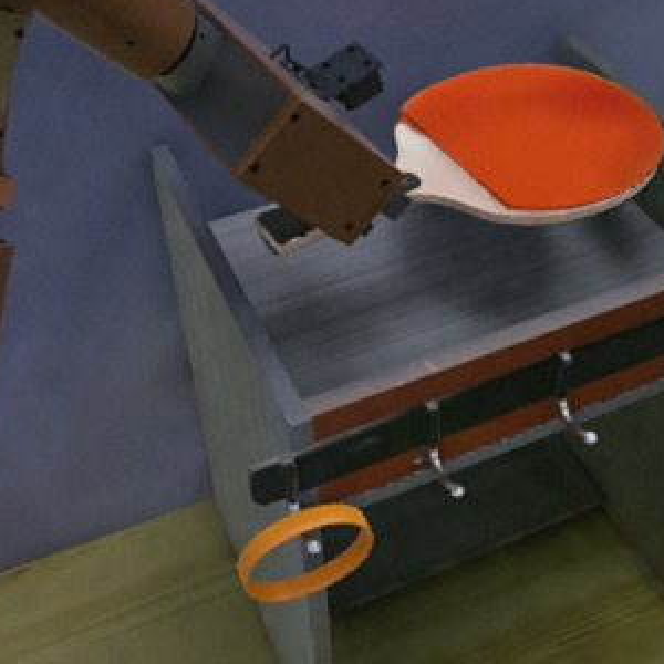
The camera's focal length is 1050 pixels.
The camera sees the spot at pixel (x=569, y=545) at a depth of 923 millimetres.
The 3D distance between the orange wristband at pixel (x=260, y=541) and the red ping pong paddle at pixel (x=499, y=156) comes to 259 millimetres.
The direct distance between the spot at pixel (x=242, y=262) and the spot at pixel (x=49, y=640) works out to 384 millimetres.
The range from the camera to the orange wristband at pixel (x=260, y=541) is 540 millimetres.
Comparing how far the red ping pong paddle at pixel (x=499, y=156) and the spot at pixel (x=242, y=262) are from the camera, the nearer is the red ping pong paddle at pixel (x=499, y=156).
